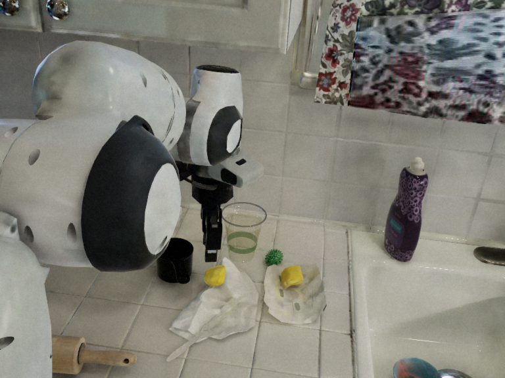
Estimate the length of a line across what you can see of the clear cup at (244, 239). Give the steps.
Real size ≈ 13.0 cm
Opposite edges: (244, 202), (244, 263)
Apparent size = 263 − 202 = 61 px
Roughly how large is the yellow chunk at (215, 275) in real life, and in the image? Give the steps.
Real size ≈ 4.3 cm
Opposite edges: (203, 278), (225, 274)
Apparent size = √((225 − 203)² + (278 − 274)²) = 22 px
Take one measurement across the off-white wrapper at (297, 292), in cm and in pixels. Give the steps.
Real size ≈ 11.3 cm
Opposite edges: (265, 292), (324, 292)
Apparent size = 324 − 265 = 59 px
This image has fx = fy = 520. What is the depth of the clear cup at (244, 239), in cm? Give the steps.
Depth = focal length × real size / apparent size = 520 × 13.0 / 61 = 110.8 cm
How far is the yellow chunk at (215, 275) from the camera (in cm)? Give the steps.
Depth = focal length × real size / apparent size = 520 × 4.3 / 22 = 101.6 cm
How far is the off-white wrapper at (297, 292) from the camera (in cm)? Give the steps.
Depth = focal length × real size / apparent size = 520 × 11.3 / 59 = 99.6 cm
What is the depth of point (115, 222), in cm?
34.9
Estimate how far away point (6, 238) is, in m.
0.344
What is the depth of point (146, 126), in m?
0.422
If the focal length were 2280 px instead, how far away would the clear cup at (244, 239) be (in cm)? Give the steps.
Depth = focal length × real size / apparent size = 2280 × 13.0 / 61 = 485.9 cm
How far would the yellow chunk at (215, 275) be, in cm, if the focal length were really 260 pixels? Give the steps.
Depth = focal length × real size / apparent size = 260 × 4.3 / 22 = 50.8 cm
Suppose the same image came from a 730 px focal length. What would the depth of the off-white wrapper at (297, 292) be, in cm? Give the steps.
Depth = focal length × real size / apparent size = 730 × 11.3 / 59 = 139.8 cm
